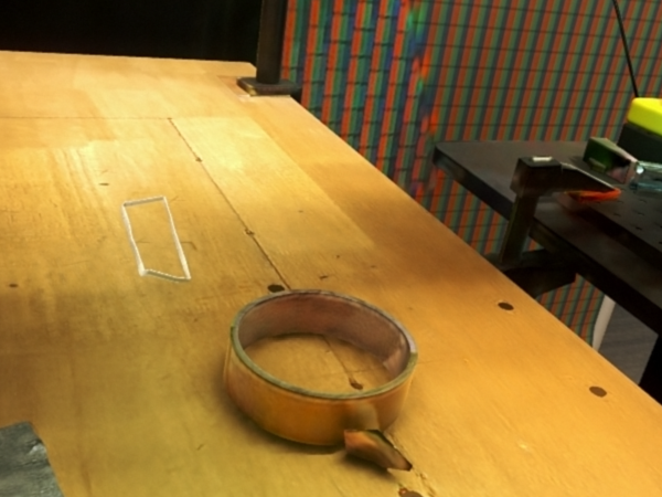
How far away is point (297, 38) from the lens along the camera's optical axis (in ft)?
3.832

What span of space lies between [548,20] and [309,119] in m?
0.817

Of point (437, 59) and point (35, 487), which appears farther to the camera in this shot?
point (437, 59)

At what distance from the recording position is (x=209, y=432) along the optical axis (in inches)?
11.65

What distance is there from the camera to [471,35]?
1.297 metres

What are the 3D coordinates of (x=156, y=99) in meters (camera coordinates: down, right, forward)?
(-0.139, -0.163, 0.695)

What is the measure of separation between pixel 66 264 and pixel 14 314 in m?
0.054

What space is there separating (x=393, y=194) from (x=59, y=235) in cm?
24.6

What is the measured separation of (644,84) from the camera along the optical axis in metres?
1.517

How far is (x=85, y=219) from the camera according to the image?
1.478 ft

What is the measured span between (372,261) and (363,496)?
198 millimetres

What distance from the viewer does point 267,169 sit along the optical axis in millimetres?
572

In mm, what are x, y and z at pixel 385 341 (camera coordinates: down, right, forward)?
(44, 26, 351)

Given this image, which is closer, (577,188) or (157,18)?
(577,188)

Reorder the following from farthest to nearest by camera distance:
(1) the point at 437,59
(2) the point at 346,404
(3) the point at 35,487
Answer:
(1) the point at 437,59 > (2) the point at 346,404 > (3) the point at 35,487

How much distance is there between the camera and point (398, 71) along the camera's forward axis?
1268mm

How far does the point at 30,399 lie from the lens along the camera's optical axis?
0.298 meters
